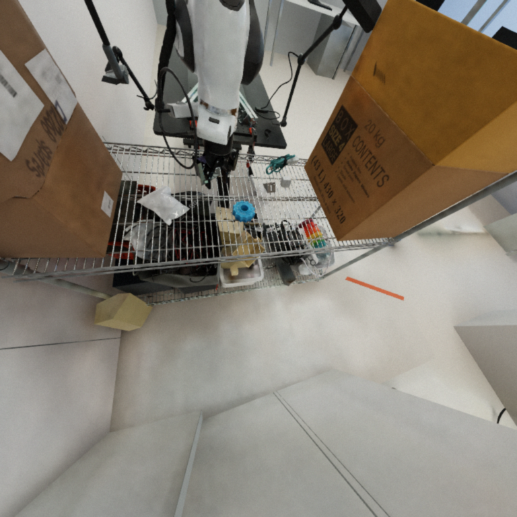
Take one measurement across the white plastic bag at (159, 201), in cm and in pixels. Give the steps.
Physical size ~ 11.7 cm
Opposite edges: (151, 192), (175, 218)
Size in pixels = sqrt((175 - 151)**2 + (218 - 192)**2) = 35 px
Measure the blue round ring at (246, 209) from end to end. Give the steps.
Physical size ~ 8.0 cm
Opposite edges: (232, 210), (255, 212)
Size in pixels = sqrt((255 - 232)**2 + (212 - 210)**2) = 23 px
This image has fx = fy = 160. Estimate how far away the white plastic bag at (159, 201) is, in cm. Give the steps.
Distance from the camera = focal length * physical size / size in pixels = 160 * 11.7 / 35 = 53.5 cm
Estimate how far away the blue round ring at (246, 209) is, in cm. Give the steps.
Distance from the camera = focal length * physical size / size in pixels = 160 * 8.0 / 23 = 55.7 cm
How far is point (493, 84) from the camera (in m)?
0.270
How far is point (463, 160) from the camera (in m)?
0.353
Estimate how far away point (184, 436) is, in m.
0.663
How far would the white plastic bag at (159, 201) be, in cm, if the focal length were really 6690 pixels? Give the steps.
Distance from the camera = focal length * physical size / size in pixels = 6690 * 11.7 / 35 = 2236.4 cm
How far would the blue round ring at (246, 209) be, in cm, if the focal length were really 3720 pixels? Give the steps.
Distance from the camera = focal length * physical size / size in pixels = 3720 * 8.0 / 23 = 1293.9 cm
